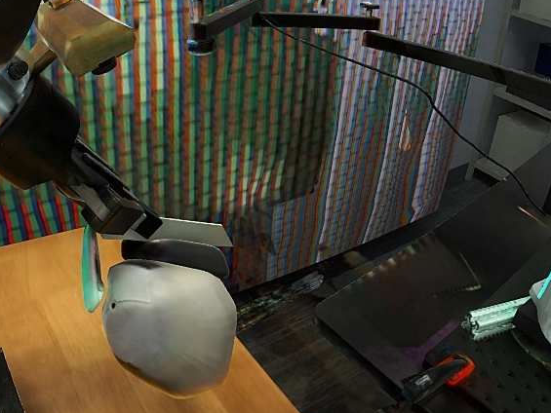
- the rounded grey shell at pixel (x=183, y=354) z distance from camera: 39.4 cm
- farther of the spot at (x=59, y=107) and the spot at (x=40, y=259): the spot at (x=40, y=259)
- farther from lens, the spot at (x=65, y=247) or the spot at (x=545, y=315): the spot at (x=65, y=247)
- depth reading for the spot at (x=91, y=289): 38.6 cm
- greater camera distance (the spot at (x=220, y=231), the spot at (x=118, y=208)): the spot at (x=220, y=231)
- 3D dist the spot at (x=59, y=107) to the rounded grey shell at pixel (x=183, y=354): 21.6 cm
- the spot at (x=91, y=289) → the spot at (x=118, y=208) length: 9.8 cm
